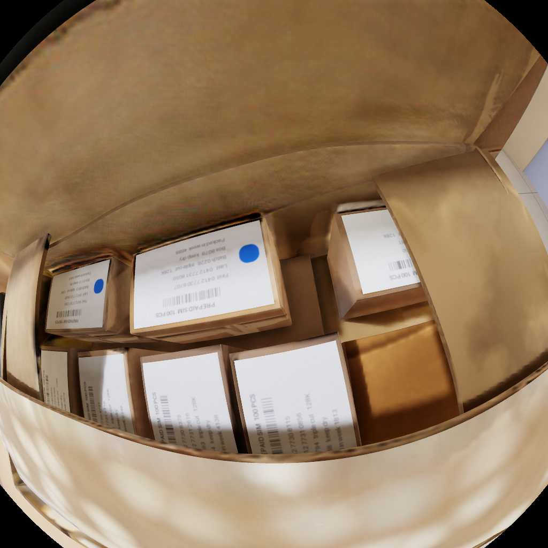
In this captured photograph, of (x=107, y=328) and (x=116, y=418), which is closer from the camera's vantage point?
(x=116, y=418)

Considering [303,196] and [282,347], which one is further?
[303,196]

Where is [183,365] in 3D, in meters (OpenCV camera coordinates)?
(-0.043, 0.043, 0.102)

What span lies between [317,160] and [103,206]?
0.345 ft

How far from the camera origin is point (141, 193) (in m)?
0.097

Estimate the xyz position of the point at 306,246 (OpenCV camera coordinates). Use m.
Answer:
(0.023, -0.019, 0.163)

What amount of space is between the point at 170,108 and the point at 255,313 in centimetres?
8.9

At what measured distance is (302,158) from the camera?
0.093 meters

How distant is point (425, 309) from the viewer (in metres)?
0.155

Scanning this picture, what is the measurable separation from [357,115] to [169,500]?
5.40 inches

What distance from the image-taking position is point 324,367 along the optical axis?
91 millimetres

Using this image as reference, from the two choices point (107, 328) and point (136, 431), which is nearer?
point (136, 431)

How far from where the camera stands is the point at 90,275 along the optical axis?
0.418 ft

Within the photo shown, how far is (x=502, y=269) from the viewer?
0.060 metres

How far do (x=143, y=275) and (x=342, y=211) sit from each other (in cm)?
12.0

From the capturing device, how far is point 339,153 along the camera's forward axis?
91 mm

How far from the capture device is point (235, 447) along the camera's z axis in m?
0.084
